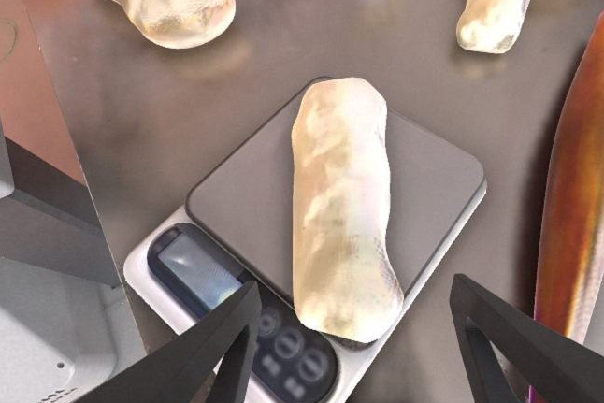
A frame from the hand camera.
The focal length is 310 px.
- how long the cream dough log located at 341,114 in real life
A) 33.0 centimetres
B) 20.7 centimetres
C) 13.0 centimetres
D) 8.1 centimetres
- C
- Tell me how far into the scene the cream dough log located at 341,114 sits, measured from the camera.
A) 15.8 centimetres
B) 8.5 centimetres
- A
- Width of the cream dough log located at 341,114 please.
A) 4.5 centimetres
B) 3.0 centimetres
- A
